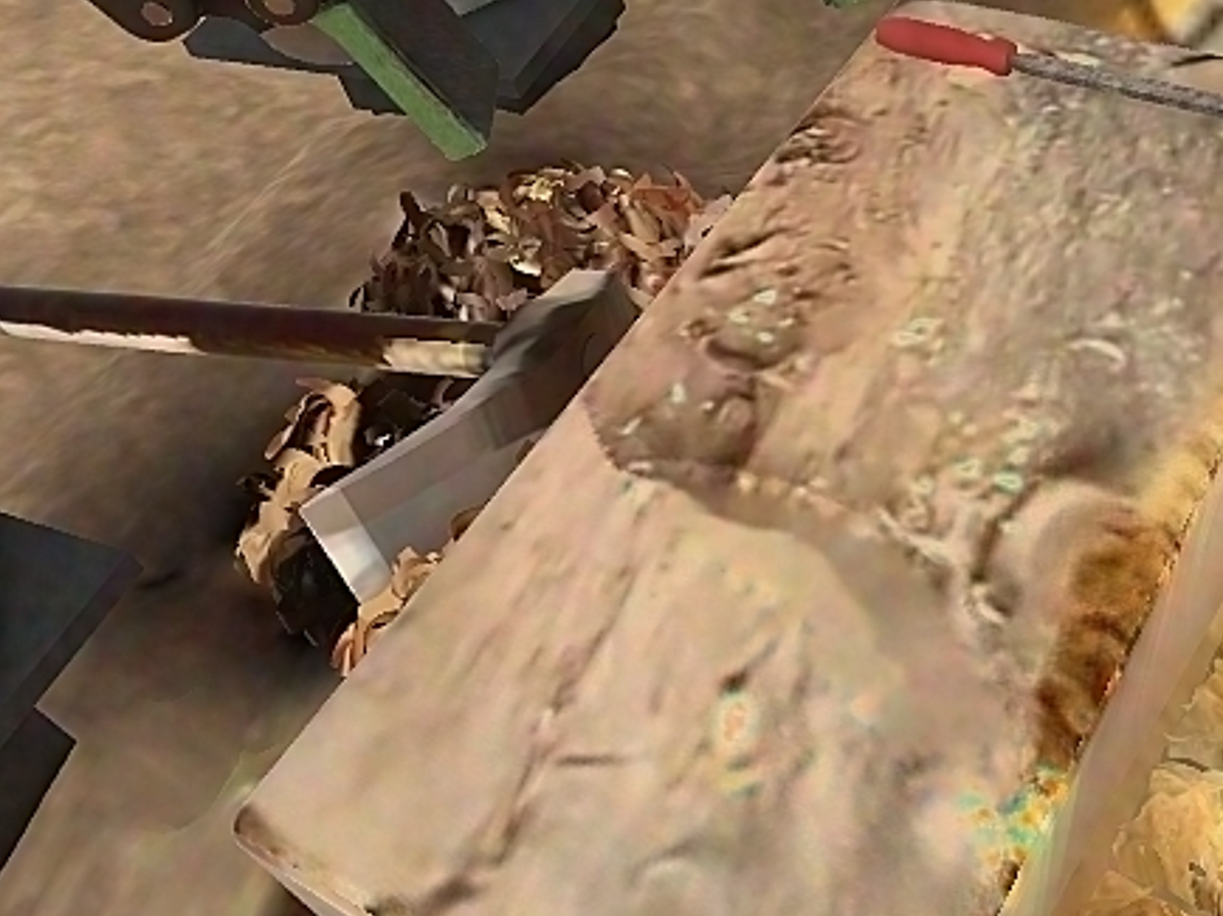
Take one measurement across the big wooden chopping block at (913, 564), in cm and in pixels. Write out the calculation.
True size ≈ 24.0 cm
Opposite edges: (584, 386), (1166, 701)
Apparent size = √((1166 − 584)² + (701 − 386)²) = 662 px
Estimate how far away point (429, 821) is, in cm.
37.8
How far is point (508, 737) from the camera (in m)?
0.392
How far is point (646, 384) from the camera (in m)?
0.480
